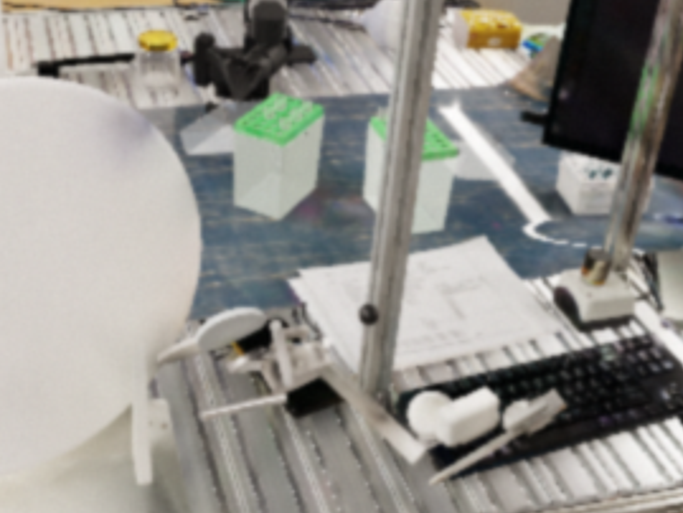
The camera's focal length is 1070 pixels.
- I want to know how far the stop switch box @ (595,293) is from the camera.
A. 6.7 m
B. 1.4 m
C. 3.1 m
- B
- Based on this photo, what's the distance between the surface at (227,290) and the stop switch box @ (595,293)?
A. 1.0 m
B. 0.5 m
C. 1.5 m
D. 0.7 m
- B
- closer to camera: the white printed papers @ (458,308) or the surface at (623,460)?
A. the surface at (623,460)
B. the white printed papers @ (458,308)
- A
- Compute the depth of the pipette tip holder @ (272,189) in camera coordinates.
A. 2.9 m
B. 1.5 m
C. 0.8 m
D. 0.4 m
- B
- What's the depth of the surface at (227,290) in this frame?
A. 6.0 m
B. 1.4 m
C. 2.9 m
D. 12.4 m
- B
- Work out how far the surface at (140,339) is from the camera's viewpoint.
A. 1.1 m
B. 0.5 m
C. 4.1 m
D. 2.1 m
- A
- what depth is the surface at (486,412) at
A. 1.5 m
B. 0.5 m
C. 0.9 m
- C
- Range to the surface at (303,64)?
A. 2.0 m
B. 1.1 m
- A
